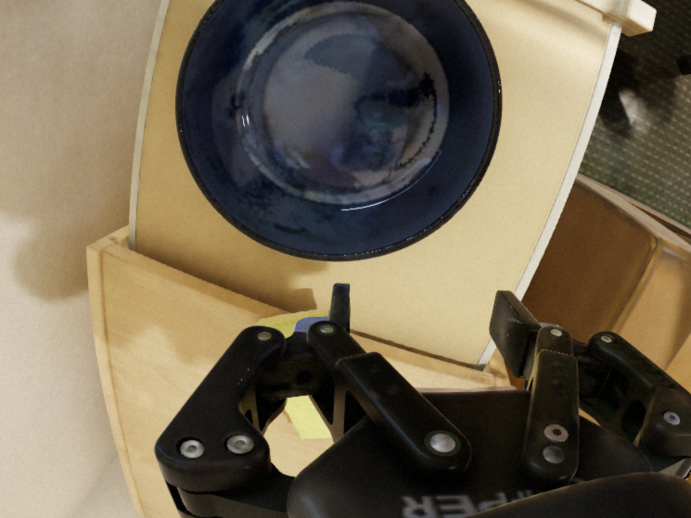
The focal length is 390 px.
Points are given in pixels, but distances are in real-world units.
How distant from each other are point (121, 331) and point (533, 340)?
36.0 cm

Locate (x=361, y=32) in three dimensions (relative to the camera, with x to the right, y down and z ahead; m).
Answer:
(0.010, -0.148, 0.225)

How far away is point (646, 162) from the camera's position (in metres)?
0.80

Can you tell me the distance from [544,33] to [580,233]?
26.2 centimetres

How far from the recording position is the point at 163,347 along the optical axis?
0.33m

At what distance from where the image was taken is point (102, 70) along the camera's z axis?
34.4cm

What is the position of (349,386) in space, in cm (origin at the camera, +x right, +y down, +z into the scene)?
(0.1, 3.1, 9.1)

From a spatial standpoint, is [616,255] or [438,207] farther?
[616,255]

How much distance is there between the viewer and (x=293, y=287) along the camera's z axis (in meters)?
0.32

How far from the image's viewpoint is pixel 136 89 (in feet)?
1.37

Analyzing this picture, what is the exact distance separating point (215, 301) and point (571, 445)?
0.28 m

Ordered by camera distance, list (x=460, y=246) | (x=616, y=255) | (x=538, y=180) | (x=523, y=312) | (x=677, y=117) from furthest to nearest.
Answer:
(x=677, y=117)
(x=616, y=255)
(x=460, y=246)
(x=538, y=180)
(x=523, y=312)

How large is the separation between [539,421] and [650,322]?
31.1 cm

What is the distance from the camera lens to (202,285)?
0.31 m

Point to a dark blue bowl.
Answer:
(273, 91)

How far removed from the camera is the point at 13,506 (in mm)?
326

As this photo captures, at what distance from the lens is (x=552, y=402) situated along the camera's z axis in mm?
78

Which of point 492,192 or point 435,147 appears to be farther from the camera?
point 492,192
